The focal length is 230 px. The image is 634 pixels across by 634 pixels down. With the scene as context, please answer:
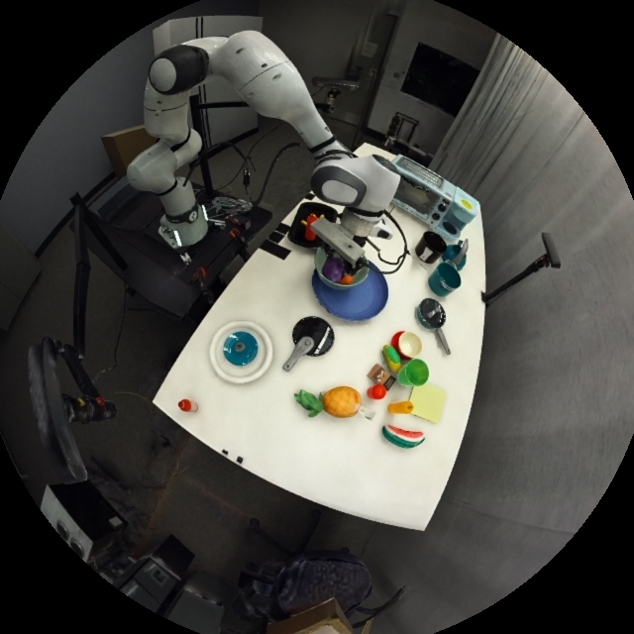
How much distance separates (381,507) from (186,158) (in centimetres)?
113.4

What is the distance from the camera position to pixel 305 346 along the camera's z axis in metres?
0.632

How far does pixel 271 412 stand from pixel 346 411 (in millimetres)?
193

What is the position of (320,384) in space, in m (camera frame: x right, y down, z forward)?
(0.009, 0.184, 0.612)

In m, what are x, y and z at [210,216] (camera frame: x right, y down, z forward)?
(-0.444, -0.420, 0.839)

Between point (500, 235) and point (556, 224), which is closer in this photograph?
point (556, 224)

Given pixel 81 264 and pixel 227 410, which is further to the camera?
pixel 227 410

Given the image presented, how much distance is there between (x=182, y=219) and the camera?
24.61 inches

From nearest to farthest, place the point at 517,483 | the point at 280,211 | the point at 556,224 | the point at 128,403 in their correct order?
the point at 517,483 < the point at 556,224 < the point at 128,403 < the point at 280,211

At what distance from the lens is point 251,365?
0.604m

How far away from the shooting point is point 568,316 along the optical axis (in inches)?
20.30

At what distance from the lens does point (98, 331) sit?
1.230 metres

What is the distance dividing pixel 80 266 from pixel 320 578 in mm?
1078

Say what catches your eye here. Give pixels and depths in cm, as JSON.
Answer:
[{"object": "light blue toaster oven", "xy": [437, 206], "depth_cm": 83.1}, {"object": "orange pineapple", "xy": [331, 404], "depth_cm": 52.9}, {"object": "watermelon slice", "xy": [408, 437], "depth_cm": 52.9}, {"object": "small cream bowl", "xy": [410, 350], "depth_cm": 68.3}, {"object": "black lid", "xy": [312, 336], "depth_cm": 65.3}, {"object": "purple fruit", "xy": [329, 266], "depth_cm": 63.4}]

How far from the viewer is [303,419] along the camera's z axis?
568 millimetres

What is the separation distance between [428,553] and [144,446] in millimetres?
1645

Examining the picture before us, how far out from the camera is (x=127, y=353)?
122.6 cm

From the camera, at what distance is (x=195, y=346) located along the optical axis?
1.970 feet
